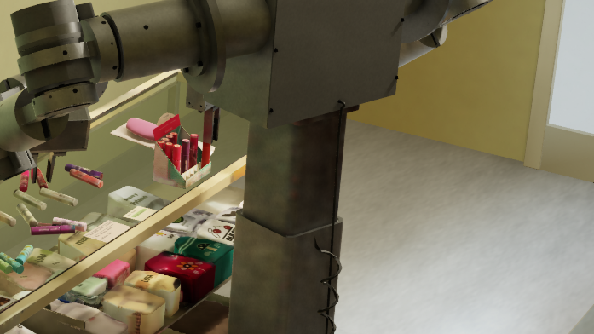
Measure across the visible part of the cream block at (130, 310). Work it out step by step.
Actual size: about 13.4 cm
Opposite edges: (101, 303), (164, 319)
Size in the image = sqrt((164 - 101)^2 + (319 - 303)^2) = 65 px
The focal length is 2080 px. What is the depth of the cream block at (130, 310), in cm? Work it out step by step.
Depth = focal length * actual size / size in the image = 2080 * 13.4 / 65 = 428.8 cm
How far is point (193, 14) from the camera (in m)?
3.468
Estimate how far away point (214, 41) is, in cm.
343.9
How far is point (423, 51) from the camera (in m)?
4.174
